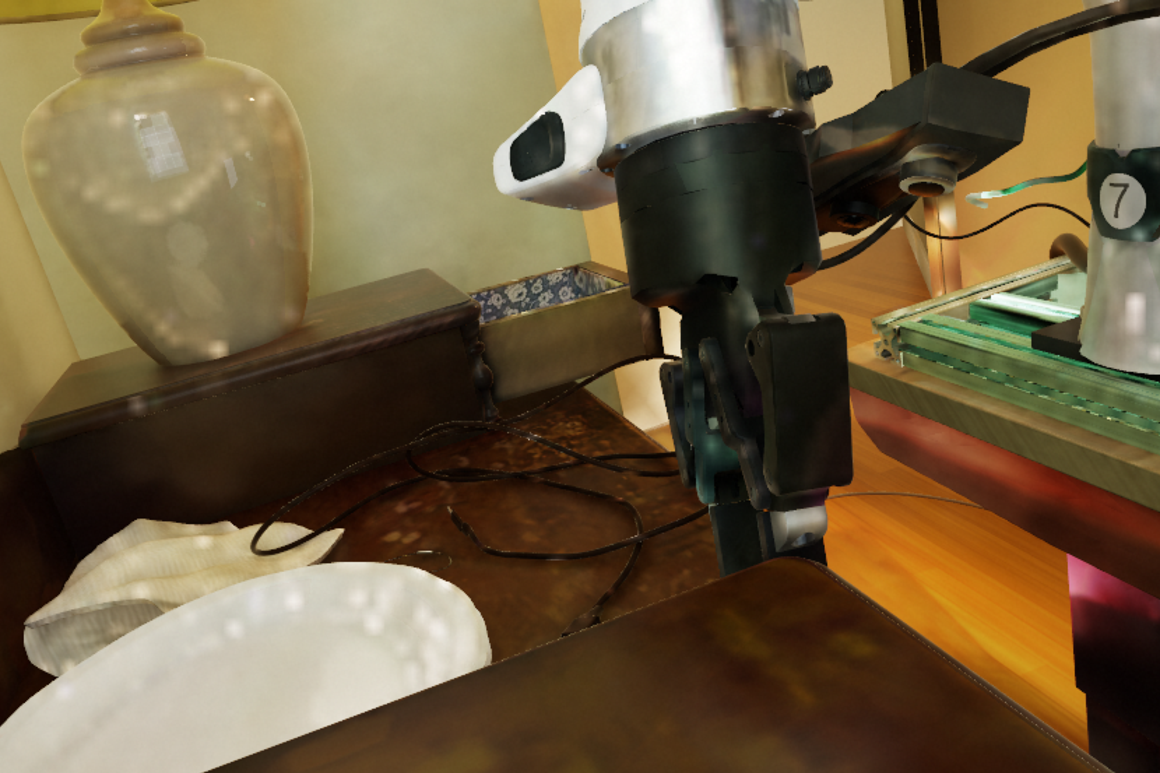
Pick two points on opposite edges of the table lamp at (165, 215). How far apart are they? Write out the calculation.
Physical size ~ 23.4 cm
Edges: (104, 308), (261, 71)
Size in the image = sqrt((261 - 104)**2 + (308 - 71)**2) = 284 px
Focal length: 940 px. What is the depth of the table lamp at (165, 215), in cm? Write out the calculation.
Distance = focal length * physical size / size in the image = 940 * 23.4 / 284 = 77.5 cm
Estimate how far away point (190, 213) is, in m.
0.73
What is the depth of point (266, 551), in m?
0.66
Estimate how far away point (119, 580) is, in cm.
60.0
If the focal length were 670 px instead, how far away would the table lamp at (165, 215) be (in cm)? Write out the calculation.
Distance = focal length * physical size / size in the image = 670 * 23.4 / 284 = 55.2 cm
